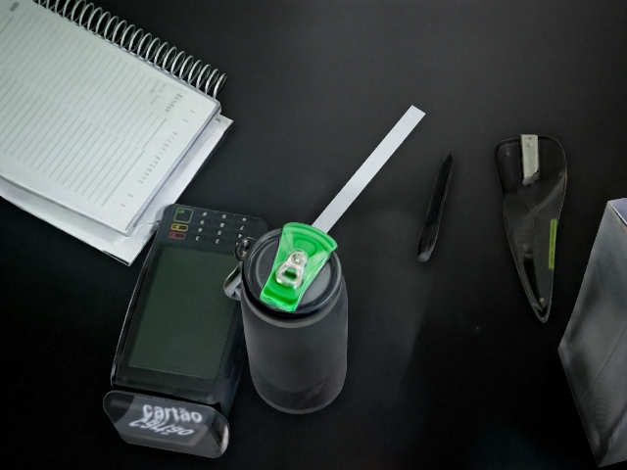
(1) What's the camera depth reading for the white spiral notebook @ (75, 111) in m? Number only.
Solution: 1.33
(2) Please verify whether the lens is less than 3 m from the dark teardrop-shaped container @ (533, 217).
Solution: yes
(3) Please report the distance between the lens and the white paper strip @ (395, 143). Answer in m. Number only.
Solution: 1.34
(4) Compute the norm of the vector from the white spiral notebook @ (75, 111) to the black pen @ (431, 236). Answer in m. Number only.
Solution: 0.30
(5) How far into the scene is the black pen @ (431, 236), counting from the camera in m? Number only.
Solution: 1.29
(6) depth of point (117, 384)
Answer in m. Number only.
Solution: 1.18
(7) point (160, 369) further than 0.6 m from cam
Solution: yes
